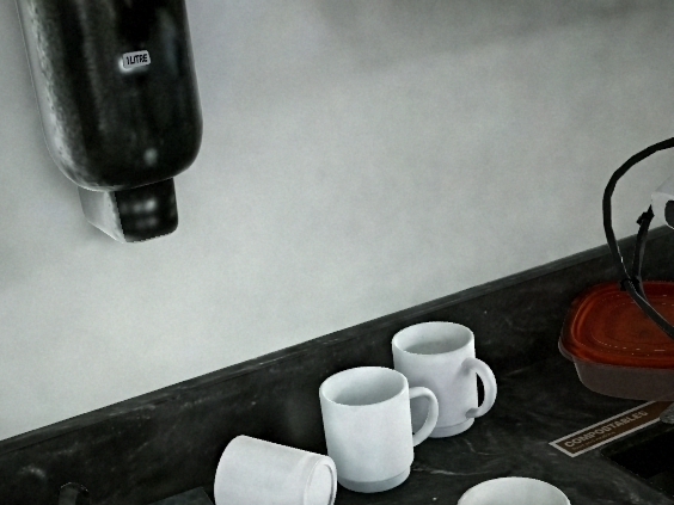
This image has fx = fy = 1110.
Operator: Edge to edge, how wide is the white mug @ [369, 465]? (Unit: centimetres) A rough figure will do.
Robot: 11
Operator: Say the depth of the white cup @ [288, 474]. (Unit: centimetres) A rough figure will do.
Robot: 91
Operator: The wall dispenser or the container @ [593, 380]: which one is farther away from the camera?
Robot: container
